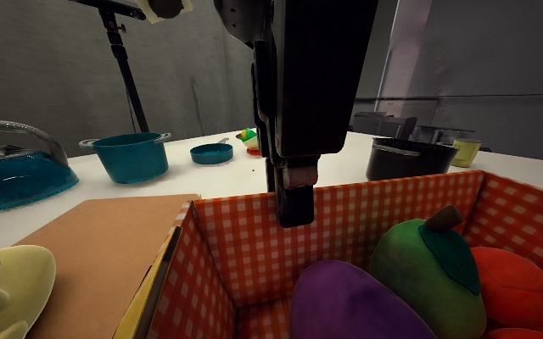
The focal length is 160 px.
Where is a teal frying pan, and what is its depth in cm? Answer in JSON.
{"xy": [208, 152], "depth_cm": 50.7}
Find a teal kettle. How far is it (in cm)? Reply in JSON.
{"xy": [24, 183], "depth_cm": 26.8}
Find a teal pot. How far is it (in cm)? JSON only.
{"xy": [128, 153], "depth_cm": 30.5}
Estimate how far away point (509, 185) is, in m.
0.14
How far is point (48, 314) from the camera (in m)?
0.12
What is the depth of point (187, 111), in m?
1.09
